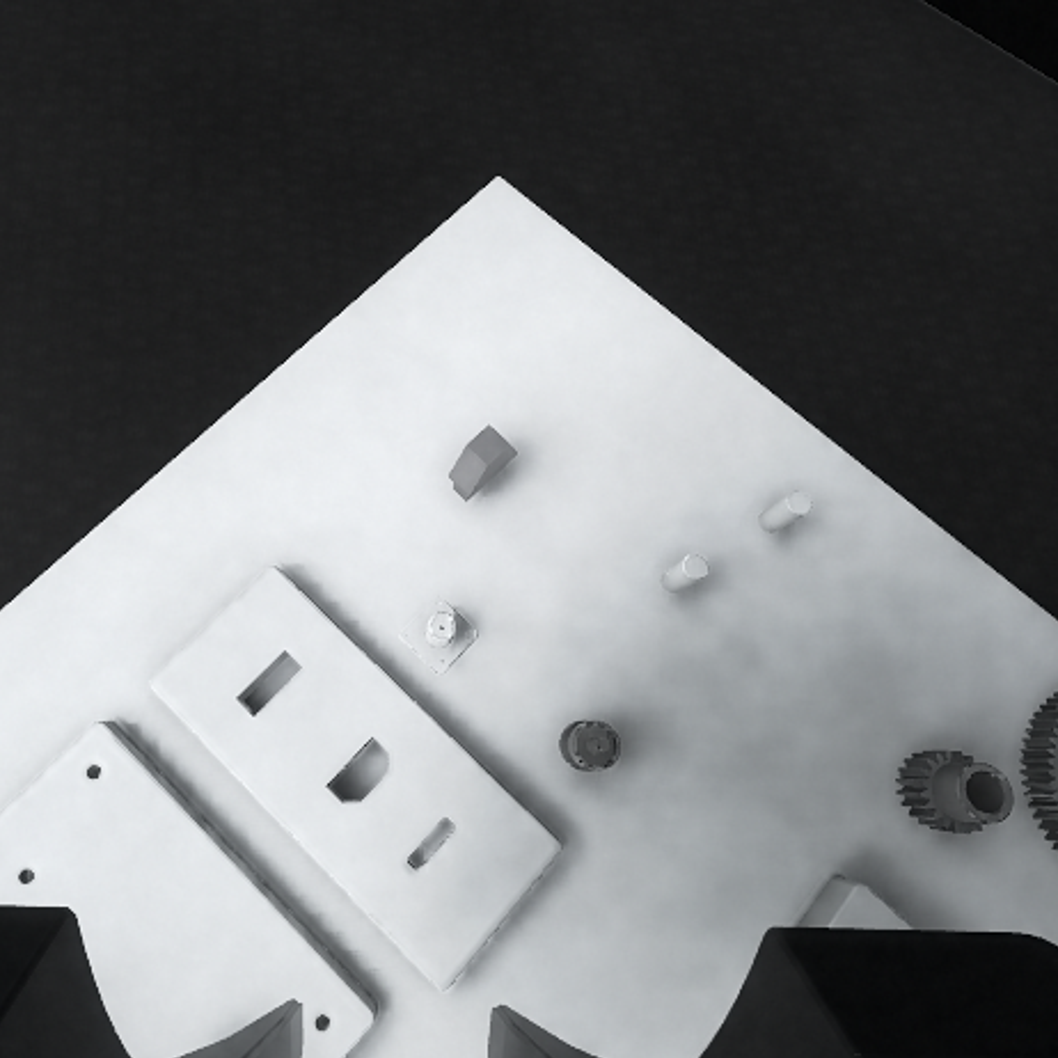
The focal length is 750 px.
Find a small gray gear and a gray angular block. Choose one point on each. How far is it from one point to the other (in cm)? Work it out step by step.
Small gray gear: at (960, 793), depth ≈ 20.3 cm
Gray angular block: at (472, 472), depth ≈ 22.4 cm
Offset across the image ≈ 15.8 cm
Depth offset = 22.4 - 20.3 = 2.1 cm
Distance = sqrt(offset across the image^2 + depth offset^2) = sqrt(15.8^2 + 2.1^2) = 15.9 cm
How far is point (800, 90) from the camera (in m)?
0.301
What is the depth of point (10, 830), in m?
0.203
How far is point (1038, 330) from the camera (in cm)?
27.5
